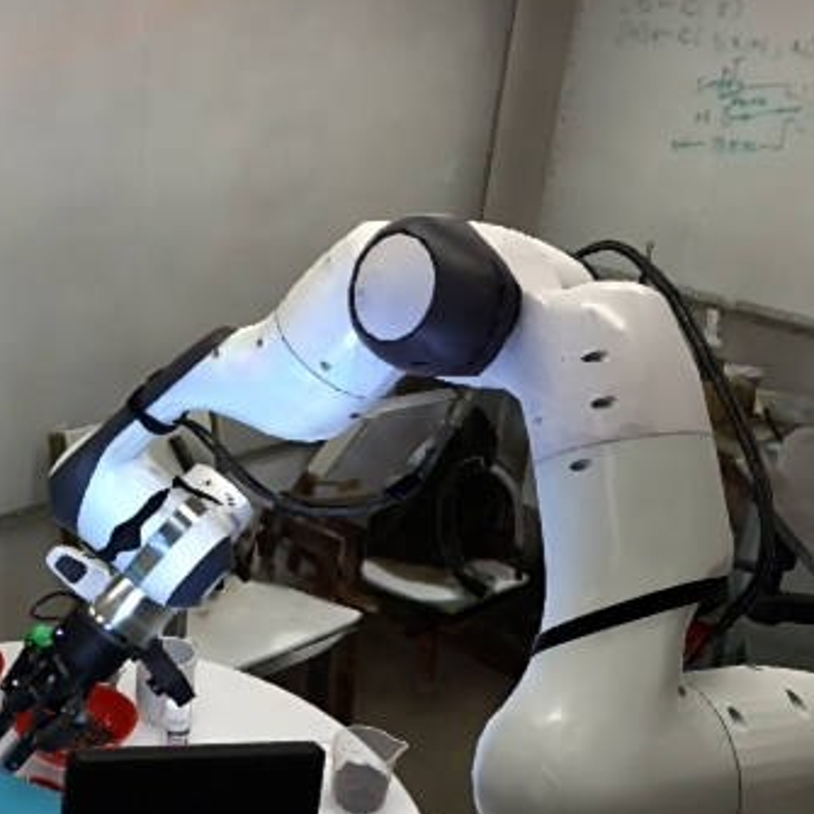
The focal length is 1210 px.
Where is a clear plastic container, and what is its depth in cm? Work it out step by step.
Location: (358, 771)
Endpoints: (336, 806), (368, 726)
Size in the image = sqrt((368 - 336)^2 + (806 - 726)^2) = 86 px
Actual size: about 10.7 cm
Depth = focal length * actual size / size in the image = 1210 * 10.7 / 86 = 150.5 cm
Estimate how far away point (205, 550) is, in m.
1.055
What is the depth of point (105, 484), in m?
1.052
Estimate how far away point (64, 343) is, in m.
2.602
